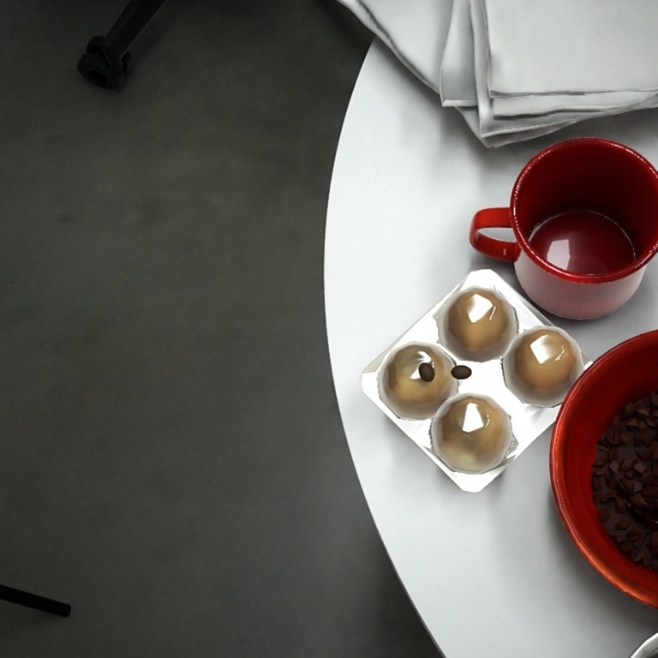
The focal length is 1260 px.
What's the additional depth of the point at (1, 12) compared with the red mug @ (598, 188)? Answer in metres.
1.00
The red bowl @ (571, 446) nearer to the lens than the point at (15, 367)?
Yes.
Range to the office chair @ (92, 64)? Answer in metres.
1.66
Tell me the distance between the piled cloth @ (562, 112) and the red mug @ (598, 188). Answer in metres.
0.05
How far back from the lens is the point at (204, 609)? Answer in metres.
1.46
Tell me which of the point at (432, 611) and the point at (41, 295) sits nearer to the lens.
point at (432, 611)
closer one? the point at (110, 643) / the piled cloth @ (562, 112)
piled cloth @ (562, 112)
